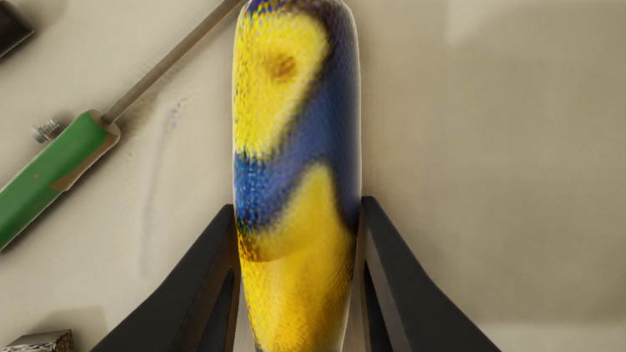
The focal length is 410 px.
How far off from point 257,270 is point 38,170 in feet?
0.209

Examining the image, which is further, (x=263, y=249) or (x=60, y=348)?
(x=60, y=348)

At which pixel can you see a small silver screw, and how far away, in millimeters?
(36, 133), 109 millimeters

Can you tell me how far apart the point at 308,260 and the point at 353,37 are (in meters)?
0.049

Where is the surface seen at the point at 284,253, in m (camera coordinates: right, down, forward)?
(-0.006, 0.016, 0.085)

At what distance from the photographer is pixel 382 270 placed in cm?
7.3

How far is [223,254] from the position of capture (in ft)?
0.283

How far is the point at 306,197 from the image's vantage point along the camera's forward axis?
83 mm

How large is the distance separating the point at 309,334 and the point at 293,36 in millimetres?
63

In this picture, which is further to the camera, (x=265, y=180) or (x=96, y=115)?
(x=96, y=115)

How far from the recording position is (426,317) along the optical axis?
6.0 cm

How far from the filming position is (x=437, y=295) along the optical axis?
65mm

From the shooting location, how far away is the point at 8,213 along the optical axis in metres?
0.105

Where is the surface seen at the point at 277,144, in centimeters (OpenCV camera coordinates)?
(-0.7, -0.6, 8.3)

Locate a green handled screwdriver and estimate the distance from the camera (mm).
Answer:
(59,172), 105 mm

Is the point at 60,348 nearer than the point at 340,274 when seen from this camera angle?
No

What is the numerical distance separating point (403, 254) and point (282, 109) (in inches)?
1.44

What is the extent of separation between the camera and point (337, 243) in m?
0.088

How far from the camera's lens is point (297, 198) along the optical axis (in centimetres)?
8.3
